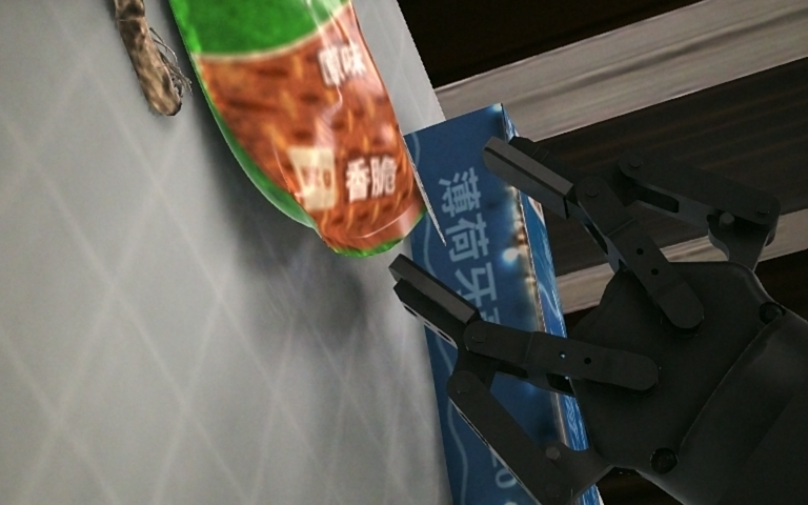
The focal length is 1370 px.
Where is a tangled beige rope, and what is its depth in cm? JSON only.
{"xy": [130, 12], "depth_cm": 37.2}
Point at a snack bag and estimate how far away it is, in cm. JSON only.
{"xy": [355, 190], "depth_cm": 43.0}
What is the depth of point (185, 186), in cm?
38.8
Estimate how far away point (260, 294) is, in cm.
42.0
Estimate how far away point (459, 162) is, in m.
0.607
